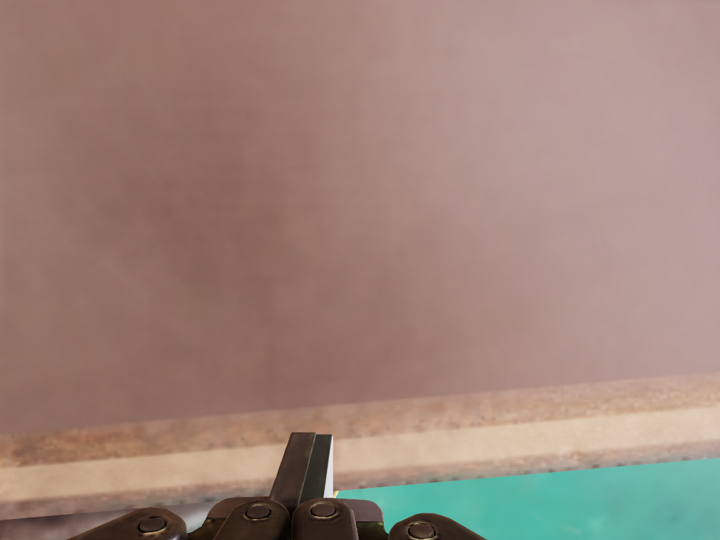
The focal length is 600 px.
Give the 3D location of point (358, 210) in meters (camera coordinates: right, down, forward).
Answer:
(-0.001, -0.018, 0.182)

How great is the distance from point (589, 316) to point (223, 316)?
115 millimetres

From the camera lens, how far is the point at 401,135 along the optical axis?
179mm

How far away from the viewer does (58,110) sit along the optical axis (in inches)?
6.95

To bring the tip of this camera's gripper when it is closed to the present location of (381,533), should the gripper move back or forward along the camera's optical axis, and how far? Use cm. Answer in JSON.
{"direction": "back", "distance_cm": 4.3}

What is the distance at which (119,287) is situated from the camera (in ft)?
0.60

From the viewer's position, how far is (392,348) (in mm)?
188

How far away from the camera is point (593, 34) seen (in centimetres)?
17.5

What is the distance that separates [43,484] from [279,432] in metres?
0.08

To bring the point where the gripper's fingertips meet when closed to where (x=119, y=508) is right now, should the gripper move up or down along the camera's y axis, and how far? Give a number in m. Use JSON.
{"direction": "down", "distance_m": 0.025}

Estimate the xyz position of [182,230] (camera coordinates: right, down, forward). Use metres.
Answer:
(-0.054, -0.012, 0.182)

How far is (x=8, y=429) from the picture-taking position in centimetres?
19.1

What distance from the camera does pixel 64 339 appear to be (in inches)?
7.34

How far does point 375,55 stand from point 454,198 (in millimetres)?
48

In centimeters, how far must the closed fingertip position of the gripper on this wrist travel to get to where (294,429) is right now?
3.4

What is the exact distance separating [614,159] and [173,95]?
0.13 m

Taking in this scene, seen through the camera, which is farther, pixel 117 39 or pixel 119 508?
pixel 119 508

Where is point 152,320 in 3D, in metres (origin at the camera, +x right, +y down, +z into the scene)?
(-0.065, 0.016, 0.186)

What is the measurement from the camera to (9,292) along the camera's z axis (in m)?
0.18

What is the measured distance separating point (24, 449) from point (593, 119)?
206 mm

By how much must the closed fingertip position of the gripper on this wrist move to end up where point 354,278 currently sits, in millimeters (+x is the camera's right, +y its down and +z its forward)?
(11, -50, 26)

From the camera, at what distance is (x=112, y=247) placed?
0.18 m

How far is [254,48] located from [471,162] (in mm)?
72
